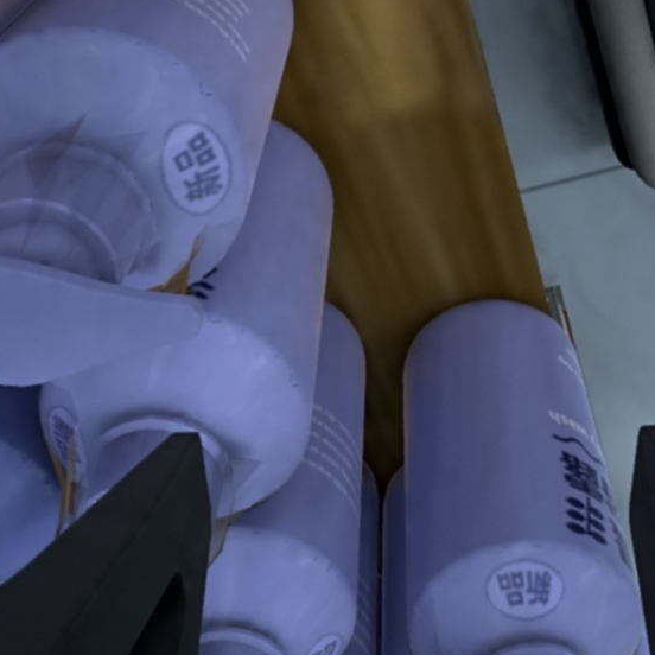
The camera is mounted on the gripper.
Query: The purple pump bottle at x=121, y=158, relative to the gripper: left side or right side?
Result: Left.
Query: How far ahead, along the approach direction, is the purple pump bottle at x=121, y=158 from the gripper fingers in inches? Write numbers in words.
Result: Five inches.
Query: What is the up/down distance the TCP must travel in the tool frame to align with the spot at x=423, y=561 in inches? Write numbers in words.
Result: Down eight inches.
